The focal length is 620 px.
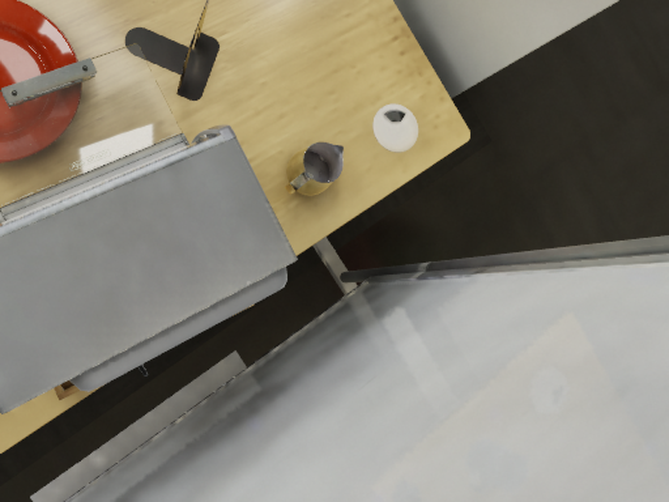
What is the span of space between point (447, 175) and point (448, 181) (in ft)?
0.06

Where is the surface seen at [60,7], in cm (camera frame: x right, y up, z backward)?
(-43.0, 38.2, -97.3)

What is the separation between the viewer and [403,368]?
906mm

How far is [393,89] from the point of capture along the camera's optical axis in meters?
1.16

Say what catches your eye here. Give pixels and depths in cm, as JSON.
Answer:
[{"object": "metal milk pitcher", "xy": [314, 162], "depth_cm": 108.9}, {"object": "black bookend", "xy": [179, 62], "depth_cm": 102.6}]

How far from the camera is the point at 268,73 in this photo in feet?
3.54

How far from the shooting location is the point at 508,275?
100.9cm

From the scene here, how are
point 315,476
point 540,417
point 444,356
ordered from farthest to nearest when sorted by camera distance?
1. point 444,356
2. point 315,476
3. point 540,417

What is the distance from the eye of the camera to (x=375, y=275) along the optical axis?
1.53 meters

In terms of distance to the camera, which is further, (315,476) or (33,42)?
(33,42)

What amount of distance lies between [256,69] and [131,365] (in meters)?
0.57

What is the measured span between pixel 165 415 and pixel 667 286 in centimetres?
104.0

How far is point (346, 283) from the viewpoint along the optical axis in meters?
1.76

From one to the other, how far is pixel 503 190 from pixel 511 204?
56 millimetres

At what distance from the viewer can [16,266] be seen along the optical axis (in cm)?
69.5

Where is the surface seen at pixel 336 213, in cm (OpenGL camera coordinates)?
(0.3, 6.6, -109.5)

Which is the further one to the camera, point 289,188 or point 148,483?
point 148,483

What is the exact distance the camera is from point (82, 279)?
71.7cm
